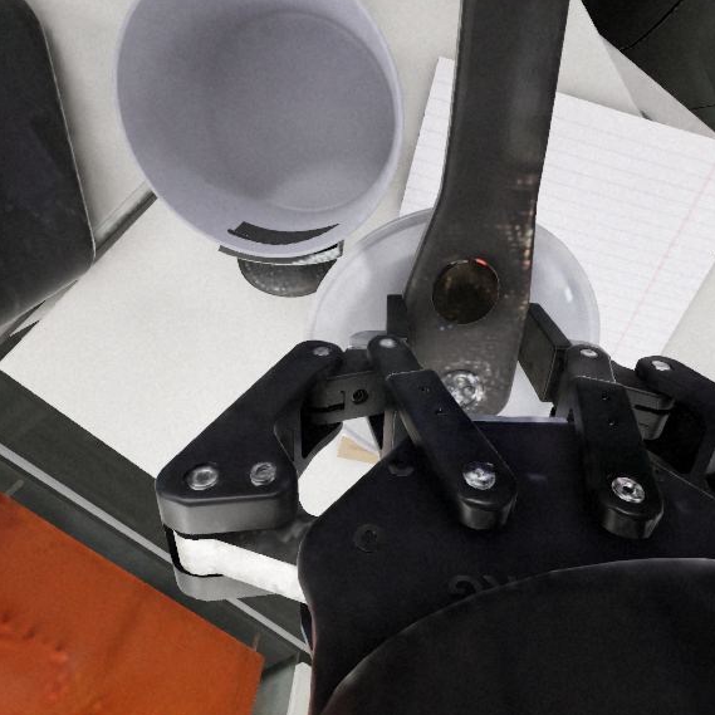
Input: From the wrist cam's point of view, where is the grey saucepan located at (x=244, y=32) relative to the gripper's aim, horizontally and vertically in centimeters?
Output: Adjust 10.9 centimeters to the left and 11.8 centimeters up.
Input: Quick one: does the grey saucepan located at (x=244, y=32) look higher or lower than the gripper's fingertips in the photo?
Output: In the photo, the grey saucepan located at (x=244, y=32) appears higher than the gripper's fingertips.
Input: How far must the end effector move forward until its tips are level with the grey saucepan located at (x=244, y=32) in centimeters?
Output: The grey saucepan located at (x=244, y=32) is 12.0 centimeters ahead.
